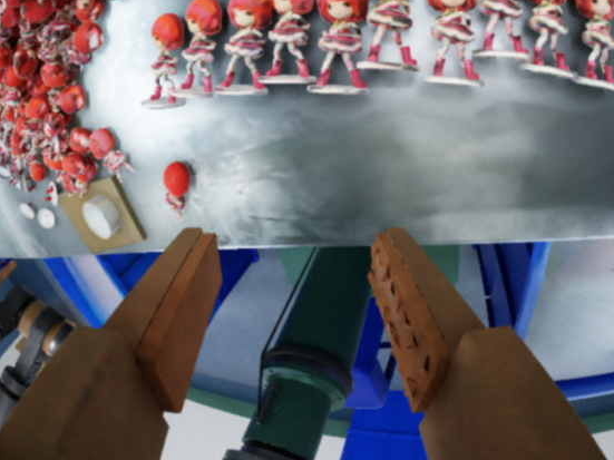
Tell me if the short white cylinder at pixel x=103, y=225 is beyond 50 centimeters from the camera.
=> No
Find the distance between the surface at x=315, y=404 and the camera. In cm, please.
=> 36.7 centimeters
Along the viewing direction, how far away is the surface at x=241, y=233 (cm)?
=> 20.2 centimeters
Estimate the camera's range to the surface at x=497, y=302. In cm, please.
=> 63.4 centimeters
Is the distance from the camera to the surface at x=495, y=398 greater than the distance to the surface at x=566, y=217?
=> No
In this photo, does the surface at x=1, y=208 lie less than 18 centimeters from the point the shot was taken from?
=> No
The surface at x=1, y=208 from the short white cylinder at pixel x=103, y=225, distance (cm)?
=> 37.3 centimeters
